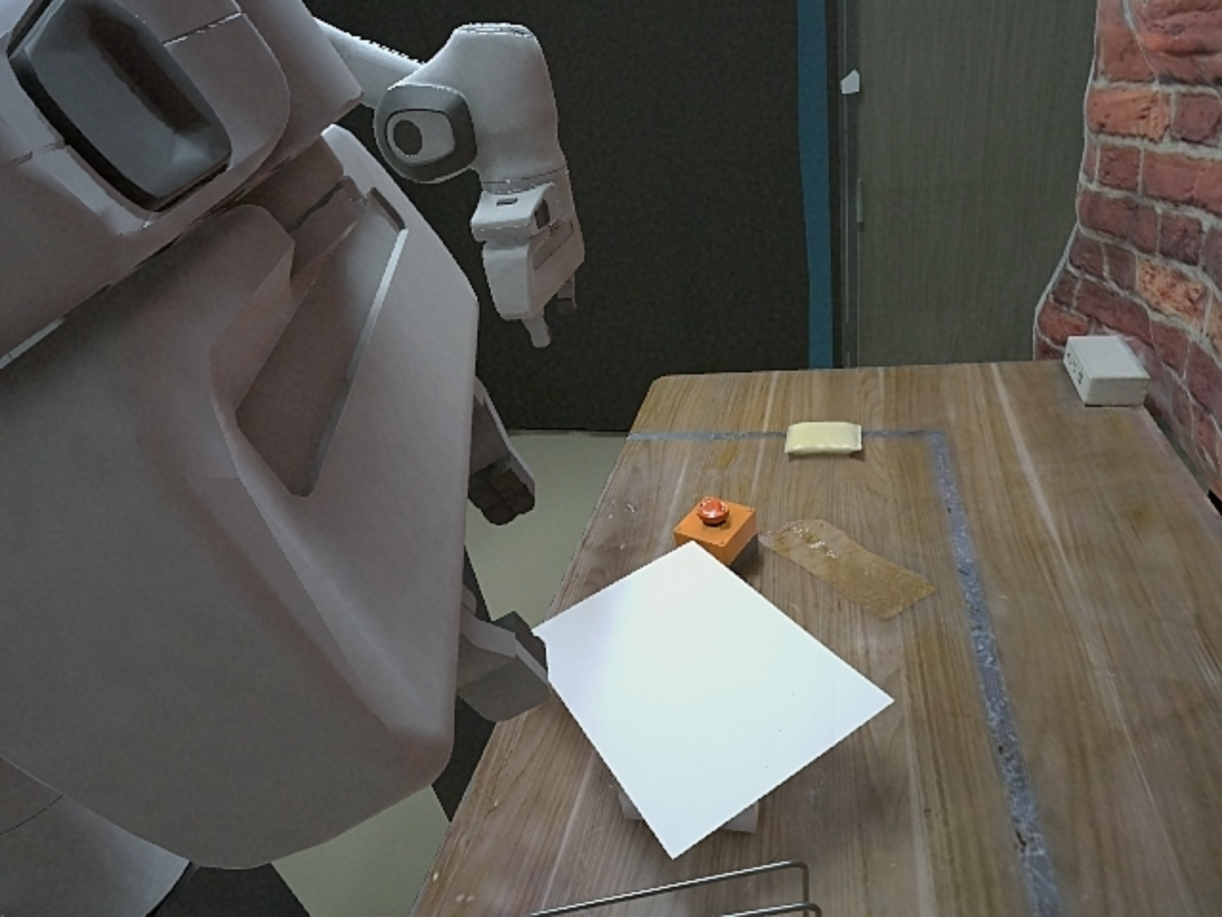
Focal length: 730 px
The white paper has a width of 8.4 inches.
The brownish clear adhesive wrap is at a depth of 34.8 inches.
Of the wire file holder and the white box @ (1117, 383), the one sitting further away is the white box.
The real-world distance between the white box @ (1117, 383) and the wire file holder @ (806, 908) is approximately 36.9 inches.
